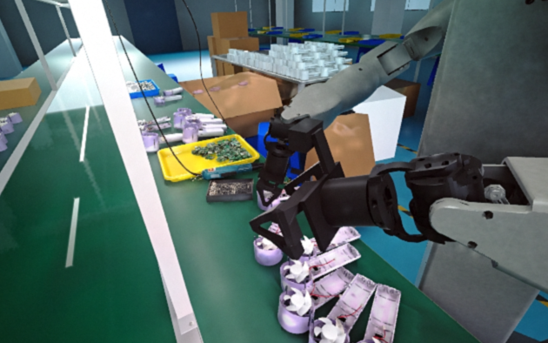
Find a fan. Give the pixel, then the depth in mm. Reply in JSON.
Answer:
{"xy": [303, 269], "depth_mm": 546}

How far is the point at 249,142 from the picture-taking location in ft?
7.443

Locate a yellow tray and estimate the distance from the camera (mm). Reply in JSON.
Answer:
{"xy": [200, 165], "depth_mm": 1011}

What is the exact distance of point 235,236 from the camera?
0.695 m

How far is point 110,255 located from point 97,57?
52.3cm

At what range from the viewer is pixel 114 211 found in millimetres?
802

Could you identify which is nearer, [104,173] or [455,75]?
[455,75]

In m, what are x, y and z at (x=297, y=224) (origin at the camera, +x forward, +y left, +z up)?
(0.315, -0.026, -0.059)

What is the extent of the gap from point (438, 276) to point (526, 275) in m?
0.339

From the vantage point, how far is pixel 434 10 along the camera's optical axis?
67.3cm

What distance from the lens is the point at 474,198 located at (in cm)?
23.4

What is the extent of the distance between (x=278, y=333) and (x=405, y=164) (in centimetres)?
38.1

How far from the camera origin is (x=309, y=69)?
2.365m

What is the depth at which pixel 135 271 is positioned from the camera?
0.614 metres

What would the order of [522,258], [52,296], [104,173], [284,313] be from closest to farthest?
[522,258] → [284,313] → [52,296] → [104,173]

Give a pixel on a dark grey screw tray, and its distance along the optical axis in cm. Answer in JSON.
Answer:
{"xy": [223, 192], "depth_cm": 84.1}

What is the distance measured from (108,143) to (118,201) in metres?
0.517

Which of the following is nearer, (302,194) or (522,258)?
(522,258)

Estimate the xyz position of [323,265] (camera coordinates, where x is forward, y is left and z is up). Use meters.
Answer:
(0.582, -0.102, -0.196)

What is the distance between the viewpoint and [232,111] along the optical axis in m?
2.070
